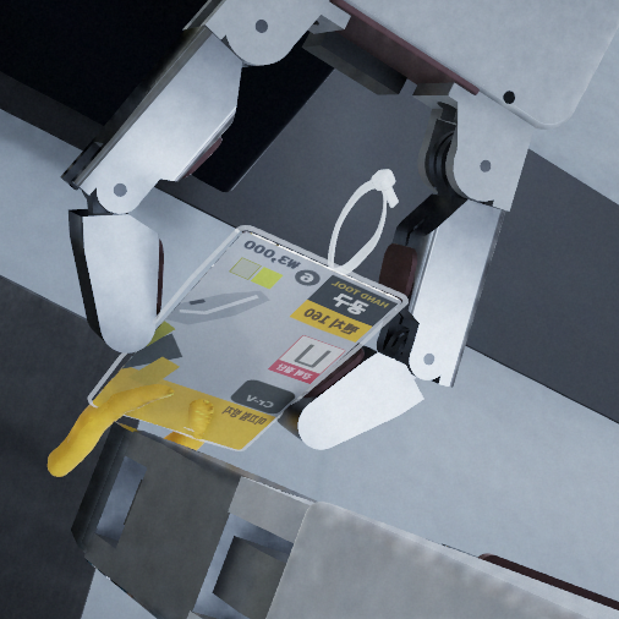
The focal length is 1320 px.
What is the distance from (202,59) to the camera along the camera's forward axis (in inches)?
19.10

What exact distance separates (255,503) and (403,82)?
0.327m

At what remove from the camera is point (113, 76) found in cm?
212.9

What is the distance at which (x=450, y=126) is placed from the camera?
1.810ft

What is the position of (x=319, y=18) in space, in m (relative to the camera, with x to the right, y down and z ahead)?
(0.004, -0.111, 0.505)

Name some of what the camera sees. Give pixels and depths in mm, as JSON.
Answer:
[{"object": "yellow pliers", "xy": [198, 393], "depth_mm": 531}]

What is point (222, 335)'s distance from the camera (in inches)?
19.51

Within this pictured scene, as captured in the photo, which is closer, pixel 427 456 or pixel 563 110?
pixel 563 110

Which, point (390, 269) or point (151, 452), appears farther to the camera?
point (390, 269)

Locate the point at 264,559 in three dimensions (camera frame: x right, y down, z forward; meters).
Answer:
(-0.008, 0.048, 0.251)

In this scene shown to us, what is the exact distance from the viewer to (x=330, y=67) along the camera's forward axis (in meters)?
2.059

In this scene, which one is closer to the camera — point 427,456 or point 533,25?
point 533,25

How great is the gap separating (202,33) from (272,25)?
0.088 ft

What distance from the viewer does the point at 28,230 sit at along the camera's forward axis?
2.198 meters

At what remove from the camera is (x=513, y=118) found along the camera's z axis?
52.9 centimetres

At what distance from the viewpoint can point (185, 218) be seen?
2.412 m

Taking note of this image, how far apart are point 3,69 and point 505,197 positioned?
1.743m

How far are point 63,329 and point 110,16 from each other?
1.104 m
